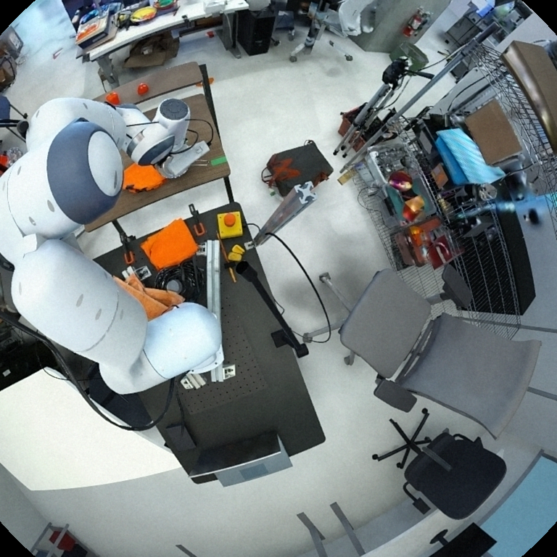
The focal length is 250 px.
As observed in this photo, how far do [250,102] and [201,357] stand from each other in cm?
193.2

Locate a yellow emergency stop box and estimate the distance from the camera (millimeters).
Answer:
[228,225], 761 millimeters

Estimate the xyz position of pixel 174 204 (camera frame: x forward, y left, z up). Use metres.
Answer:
(1.518, 0.678, 0.479)

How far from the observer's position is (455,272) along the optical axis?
969 mm

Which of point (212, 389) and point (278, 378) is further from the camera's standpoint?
point (278, 378)

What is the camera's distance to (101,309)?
22.2cm

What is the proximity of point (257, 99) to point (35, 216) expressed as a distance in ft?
6.550

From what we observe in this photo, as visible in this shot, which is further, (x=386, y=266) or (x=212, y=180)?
(x=386, y=266)

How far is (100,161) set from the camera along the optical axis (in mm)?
170

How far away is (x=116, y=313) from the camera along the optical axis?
0.246 meters

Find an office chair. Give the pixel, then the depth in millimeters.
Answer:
[459, 358], 971 millimeters

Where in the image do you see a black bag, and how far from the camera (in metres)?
(299,172), 1.513 metres

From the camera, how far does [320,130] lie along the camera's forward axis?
1713 mm

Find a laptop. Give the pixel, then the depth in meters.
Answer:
(223,464), 0.641 meters

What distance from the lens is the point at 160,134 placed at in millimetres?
467

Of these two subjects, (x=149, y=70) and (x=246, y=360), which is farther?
(x=149, y=70)

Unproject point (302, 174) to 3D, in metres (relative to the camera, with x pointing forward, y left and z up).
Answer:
(1.521, -0.154, 0.660)

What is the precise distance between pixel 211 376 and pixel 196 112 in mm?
1028

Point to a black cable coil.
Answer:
[196, 294]

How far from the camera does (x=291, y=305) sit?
5.363 feet

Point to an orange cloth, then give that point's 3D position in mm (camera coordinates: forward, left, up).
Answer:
(173, 235), at (785, 346, 143)

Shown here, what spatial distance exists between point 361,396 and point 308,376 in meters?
0.474

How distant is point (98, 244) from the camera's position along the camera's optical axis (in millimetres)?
1405
